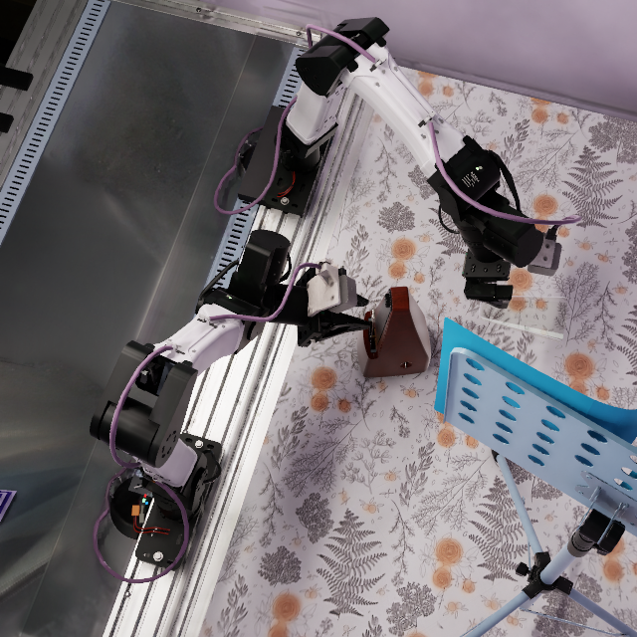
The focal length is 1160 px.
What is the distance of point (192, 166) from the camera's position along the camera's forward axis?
77.62 inches

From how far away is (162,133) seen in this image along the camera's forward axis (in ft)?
6.556

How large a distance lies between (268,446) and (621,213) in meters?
0.703

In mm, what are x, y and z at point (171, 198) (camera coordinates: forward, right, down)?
(1948, -247, -202)

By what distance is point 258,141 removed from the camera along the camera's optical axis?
196.5cm

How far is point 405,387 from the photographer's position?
71.19 inches

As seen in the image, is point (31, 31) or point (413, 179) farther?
point (31, 31)

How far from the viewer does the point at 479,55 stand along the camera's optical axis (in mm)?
1997

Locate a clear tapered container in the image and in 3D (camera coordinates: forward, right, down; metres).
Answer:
[545, 318], at (1.846, 0.363, -0.001)

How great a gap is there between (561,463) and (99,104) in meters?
1.176

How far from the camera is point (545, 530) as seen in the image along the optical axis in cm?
171.4

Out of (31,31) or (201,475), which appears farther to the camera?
(31,31)

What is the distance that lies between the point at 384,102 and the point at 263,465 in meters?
0.594

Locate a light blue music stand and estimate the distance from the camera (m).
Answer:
[572, 428], 1.076 m

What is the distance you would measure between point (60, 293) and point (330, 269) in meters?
0.530

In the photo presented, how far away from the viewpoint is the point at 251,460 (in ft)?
5.865

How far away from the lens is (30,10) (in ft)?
8.575

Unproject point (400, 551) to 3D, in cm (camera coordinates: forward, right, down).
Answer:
(170.7, 12.1, 34.5)

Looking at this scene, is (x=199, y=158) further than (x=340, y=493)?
Yes
